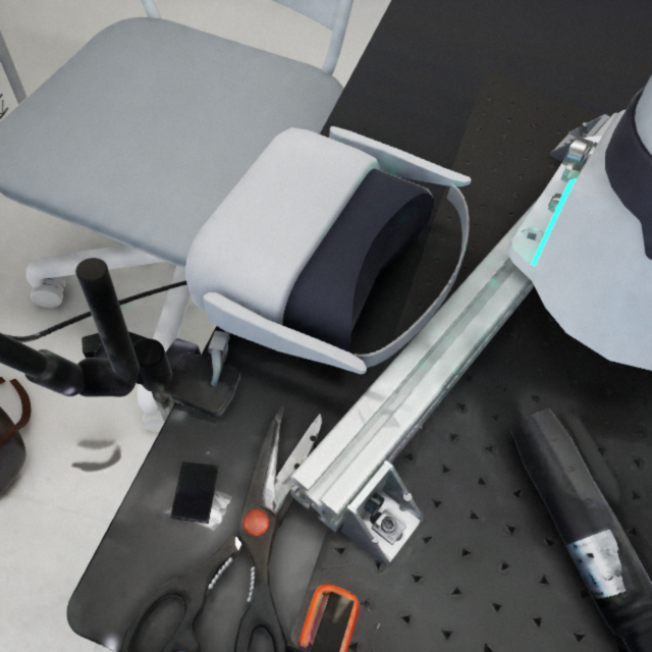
**Length of the straight line joining the scissors located at (269, 506) and the headset located at (313, 193)? Tell me briefly.**
The distance is about 22.6 centimeters.

**Along the viewing direction, how far away is the headset located at (313, 193)? Tell me briefly.**
About 48.9 centimeters from the camera.

**What's the spatial distance between the spot at (633, 102) and the spot at (332, 347)? Tell me briefly.**
Somewhere around 23.2 centimeters.

